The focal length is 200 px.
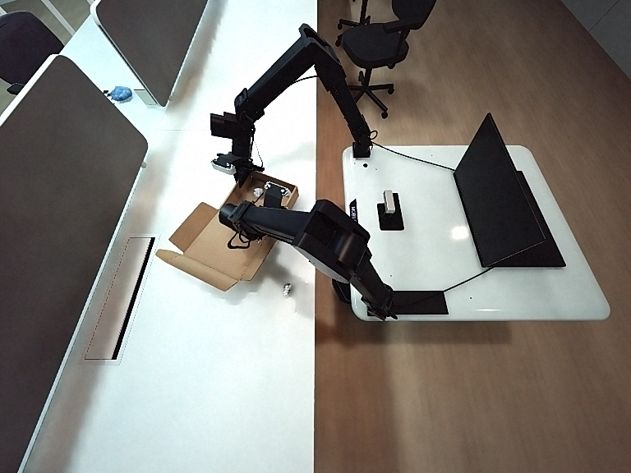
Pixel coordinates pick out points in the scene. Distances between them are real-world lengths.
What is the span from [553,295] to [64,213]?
145.8cm

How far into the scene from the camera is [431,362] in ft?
3.96

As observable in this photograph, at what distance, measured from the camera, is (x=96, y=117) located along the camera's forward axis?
2.090 feet

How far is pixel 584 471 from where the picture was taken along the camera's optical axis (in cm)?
102.5

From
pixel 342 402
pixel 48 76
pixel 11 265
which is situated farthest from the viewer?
pixel 342 402

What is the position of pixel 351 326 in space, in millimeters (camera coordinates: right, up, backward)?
(227, -571, -1282)

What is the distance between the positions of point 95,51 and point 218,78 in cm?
77.3

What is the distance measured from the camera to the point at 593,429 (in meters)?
1.08

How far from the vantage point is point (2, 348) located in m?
0.45

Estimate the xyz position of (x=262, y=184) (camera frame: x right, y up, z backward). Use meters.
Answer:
(-0.203, 0.199, -0.772)

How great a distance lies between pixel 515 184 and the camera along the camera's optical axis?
0.49 metres

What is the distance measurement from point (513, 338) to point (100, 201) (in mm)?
2145

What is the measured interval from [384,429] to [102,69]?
8.015 ft

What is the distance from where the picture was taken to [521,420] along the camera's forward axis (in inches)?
43.38

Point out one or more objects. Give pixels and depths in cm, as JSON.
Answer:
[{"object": "laptop", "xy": [492, 215], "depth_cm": 58.3}, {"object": "hatch cover", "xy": [134, 255], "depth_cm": 68.6}]

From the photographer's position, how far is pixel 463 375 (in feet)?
3.87

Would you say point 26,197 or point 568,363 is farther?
point 568,363

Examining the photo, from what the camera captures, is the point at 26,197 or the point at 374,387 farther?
the point at 374,387
